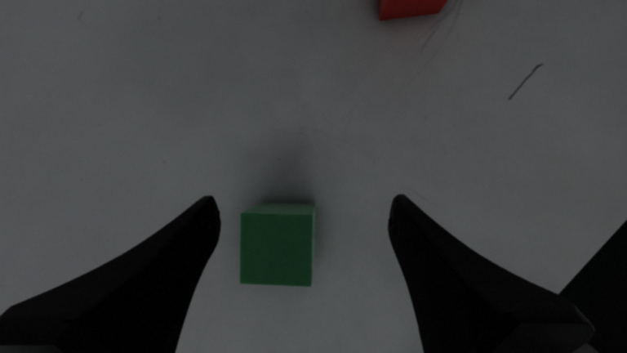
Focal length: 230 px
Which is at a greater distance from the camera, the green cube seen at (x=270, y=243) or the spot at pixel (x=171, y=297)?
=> The more distant is the green cube seen at (x=270, y=243).
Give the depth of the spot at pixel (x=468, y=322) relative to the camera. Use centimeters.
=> 6.2 centimeters from the camera.
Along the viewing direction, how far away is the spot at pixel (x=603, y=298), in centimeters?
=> I'd say 23.3 centimeters.
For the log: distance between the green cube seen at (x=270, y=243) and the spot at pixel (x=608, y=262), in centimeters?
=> ~33.5 centimeters
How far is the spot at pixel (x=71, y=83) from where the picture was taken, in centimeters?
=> 21.4 centimeters, roughly.
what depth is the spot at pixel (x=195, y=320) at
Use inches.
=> 8.5 inches or so.
